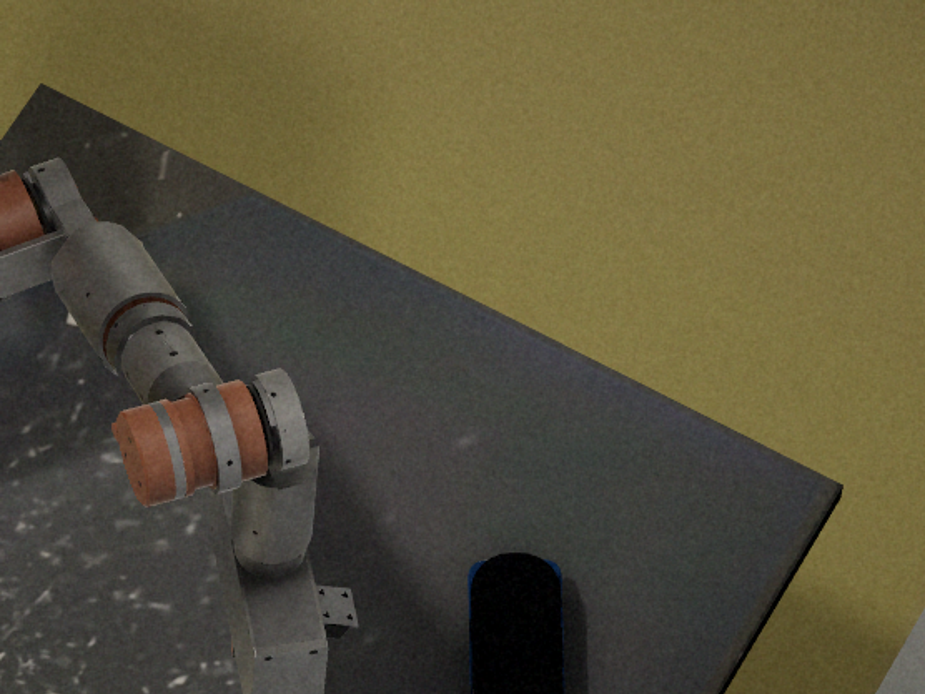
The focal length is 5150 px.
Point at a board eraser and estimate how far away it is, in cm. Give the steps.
Pixel: (511, 664)
Opposite edges: (469, 652), (563, 650)
Apparent span = √((563 − 469)² + (652 − 650)²) = 94 px
Physical span ≈ 6.0 cm
Depth = focal length × physical span / apparent span = 5150 × 6.0 / 94 = 328.7 cm
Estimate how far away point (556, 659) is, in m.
3.27
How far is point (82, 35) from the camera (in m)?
4.36
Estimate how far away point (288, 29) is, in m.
4.38
